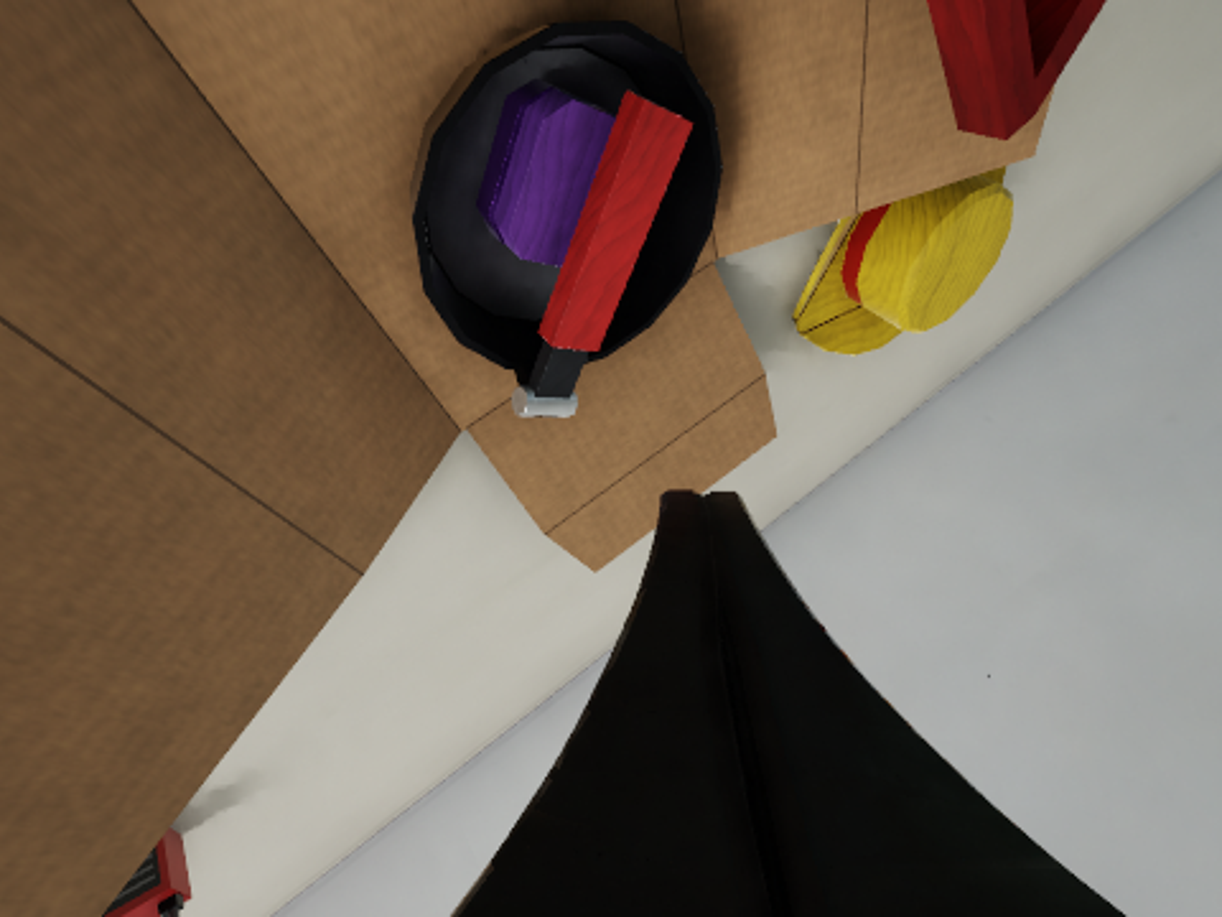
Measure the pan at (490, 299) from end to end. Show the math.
True span ≈ 9.9 cm
Endpoints: (445, 325), (681, 54)
Span in the image = √((681 − 445)² + (325 − 54)²) = 359 px
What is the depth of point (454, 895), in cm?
38.5
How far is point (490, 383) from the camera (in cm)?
23.6
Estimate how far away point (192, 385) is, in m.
0.153
